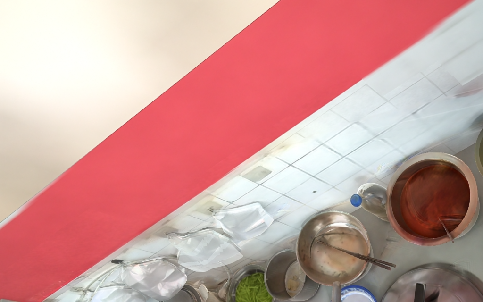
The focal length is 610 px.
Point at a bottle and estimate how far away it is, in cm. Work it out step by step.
Position in the image: (368, 199)
Edge pixels: (368, 211), (381, 186)
Span in pixels = sqrt((381 - 368)^2 + (211 - 186)^2) = 28 px
Actual span: about 8.4 cm
Depth = focal length * actual span / span in pixels = 610 * 8.4 / 28 = 183.0 cm
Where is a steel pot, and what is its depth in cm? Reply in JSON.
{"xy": [284, 267], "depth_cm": 204.7}
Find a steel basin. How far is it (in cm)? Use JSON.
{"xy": [342, 224], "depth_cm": 189.4}
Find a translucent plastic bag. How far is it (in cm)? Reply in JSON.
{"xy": [214, 251], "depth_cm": 184.8}
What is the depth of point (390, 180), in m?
1.77
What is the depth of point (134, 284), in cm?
197.1
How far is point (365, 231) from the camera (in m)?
1.81
